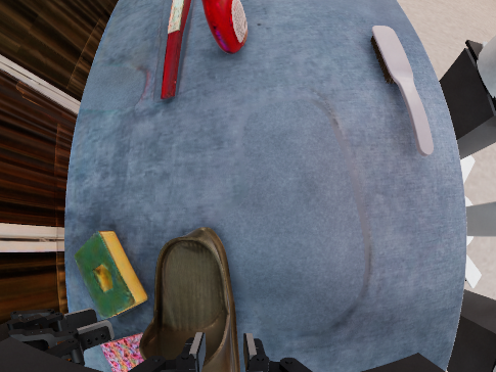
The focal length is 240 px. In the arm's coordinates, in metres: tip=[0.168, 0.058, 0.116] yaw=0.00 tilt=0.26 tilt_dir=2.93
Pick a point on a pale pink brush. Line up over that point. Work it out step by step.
Pale pink brush: pixel (384, 38)
Going straight down, the gripper lands at: (249, 307)
Offset right in the picture ≈ 0.208 m
Offset up in the picture ≈ 0.349 m
Picture right, in the arm's axes = (cos(yaw), sin(yaw)) = (cos(0.00), sin(0.00)) = (1.000, 0.000)
Picture up, in the arm's axes = (-sin(yaw), cos(yaw)) = (0.000, 1.000)
Move = offset right × picture right + offset up × picture up = 0.208 × (1.000, 0.000) + 0.349 × (0.000, 1.000) = (0.208, 0.349) m
Goal = tip + move = (0.168, 0.058) + (0.208, 0.349) = (0.376, 0.407) m
Length of the move = √(0.208² + 0.349²) = 0.406 m
Already lined up (within 0.02 m)? 0.406 ≥ 0.02, so no
